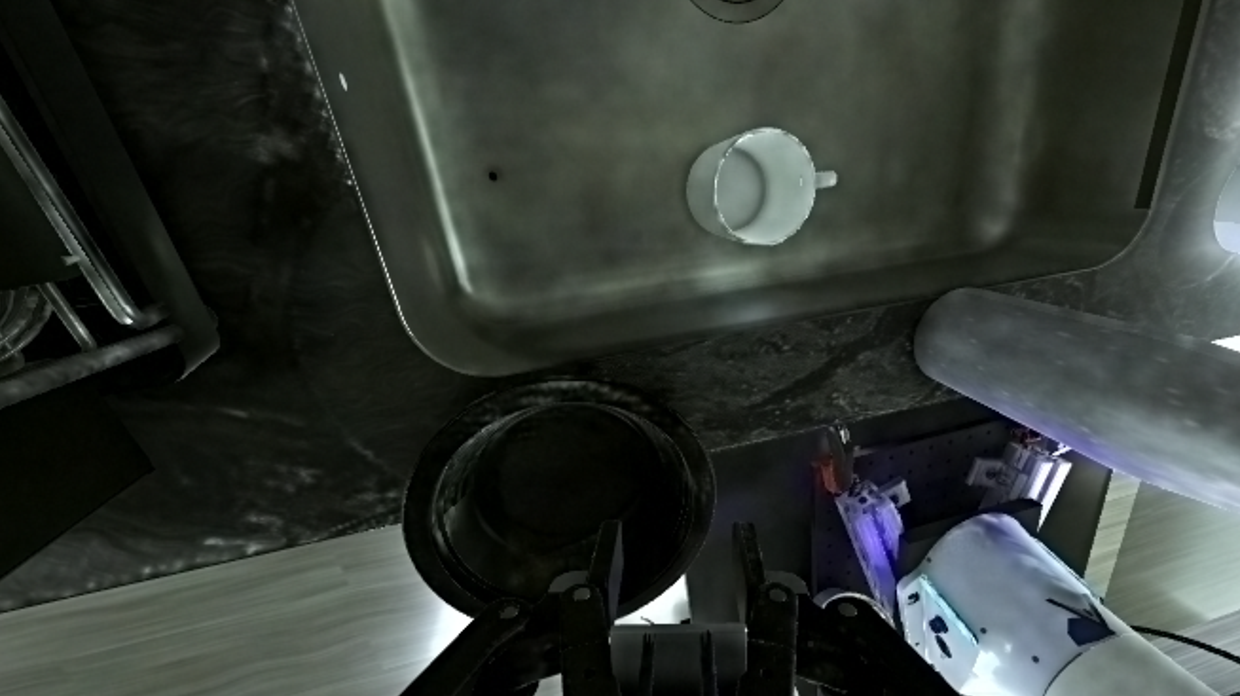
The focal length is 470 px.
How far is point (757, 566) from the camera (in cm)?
15.0
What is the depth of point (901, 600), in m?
0.511
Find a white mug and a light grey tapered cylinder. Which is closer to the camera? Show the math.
White mug: pixel (763, 196), depth ≈ 41.3 cm
Light grey tapered cylinder: pixel (1094, 404), depth ≈ 21.8 cm
Comparison: 21.8 < 41.3
Answer: light grey tapered cylinder
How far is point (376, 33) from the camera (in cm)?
30.0
